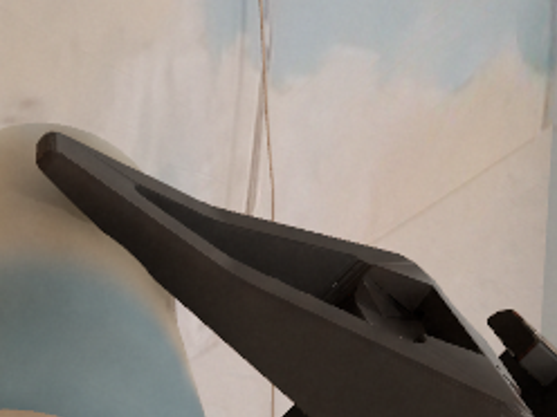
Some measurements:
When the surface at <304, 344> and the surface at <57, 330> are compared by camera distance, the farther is the surface at <304, 344>.
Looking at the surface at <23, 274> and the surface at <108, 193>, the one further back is the surface at <108, 193>.
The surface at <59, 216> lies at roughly 8.0 inches from the camera.
